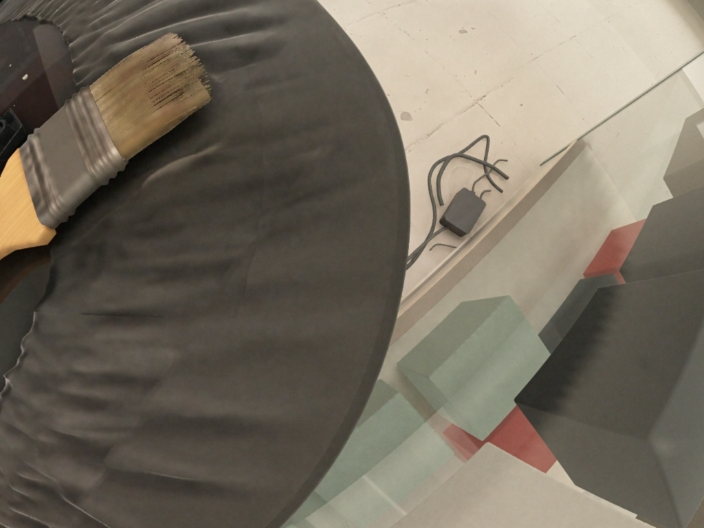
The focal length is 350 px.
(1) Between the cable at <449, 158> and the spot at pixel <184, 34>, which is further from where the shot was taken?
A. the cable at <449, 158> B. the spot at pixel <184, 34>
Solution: A
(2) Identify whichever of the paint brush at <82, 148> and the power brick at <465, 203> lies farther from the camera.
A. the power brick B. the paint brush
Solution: A
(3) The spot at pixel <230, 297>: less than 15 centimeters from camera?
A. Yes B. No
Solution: A
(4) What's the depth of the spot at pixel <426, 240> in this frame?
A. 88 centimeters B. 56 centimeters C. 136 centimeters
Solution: B
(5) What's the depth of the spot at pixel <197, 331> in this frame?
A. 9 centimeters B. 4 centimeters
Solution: A
